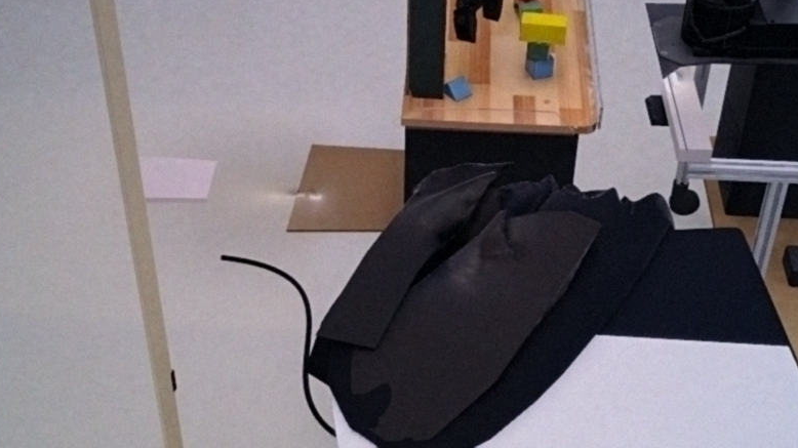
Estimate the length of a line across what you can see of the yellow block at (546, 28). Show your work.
Real size ≈ 6.1 cm
Edges: (520, 26), (567, 30)
Apparent size = √((567 − 520)² + (30 − 26)²) = 47 px
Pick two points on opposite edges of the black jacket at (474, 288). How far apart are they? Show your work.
Real size ≈ 26.0 cm
Edges: (387, 225), (573, 360)
Apparent size = √((573 − 387)² + (360 − 225)²) = 230 px
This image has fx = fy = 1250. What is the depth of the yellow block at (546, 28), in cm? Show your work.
Depth = focal length × real size / apparent size = 1250 × 6.1 / 47 = 162.2 cm
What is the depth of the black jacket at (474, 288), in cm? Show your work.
Depth = focal length × real size / apparent size = 1250 × 26.0 / 230 = 141.3 cm
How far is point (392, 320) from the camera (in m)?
1.36
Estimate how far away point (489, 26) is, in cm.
180.1
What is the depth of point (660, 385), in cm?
130.9
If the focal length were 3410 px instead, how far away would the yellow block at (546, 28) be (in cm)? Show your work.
Depth = focal length × real size / apparent size = 3410 × 6.1 / 47 = 442.6 cm
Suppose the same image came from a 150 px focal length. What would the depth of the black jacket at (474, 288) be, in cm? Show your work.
Depth = focal length × real size / apparent size = 150 × 26.0 / 230 = 17.0 cm
